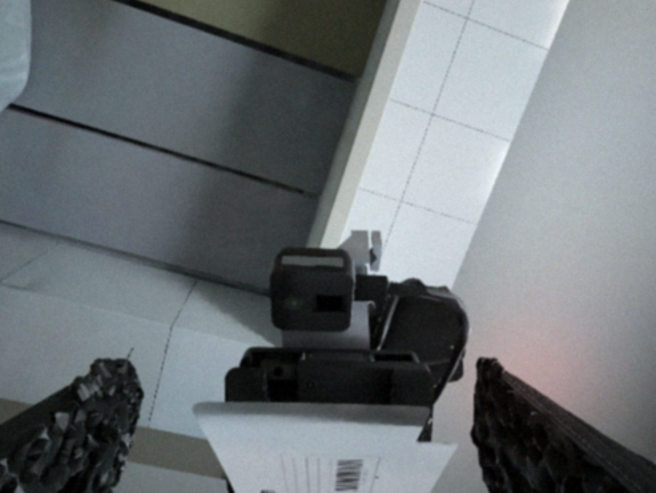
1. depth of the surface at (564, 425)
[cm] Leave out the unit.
7
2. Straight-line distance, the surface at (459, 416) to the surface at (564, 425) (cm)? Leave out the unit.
190
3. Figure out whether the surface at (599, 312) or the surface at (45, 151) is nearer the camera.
surface at (45, 151)
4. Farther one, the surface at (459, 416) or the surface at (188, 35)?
surface at (459, 416)
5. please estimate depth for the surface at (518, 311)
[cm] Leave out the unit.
165
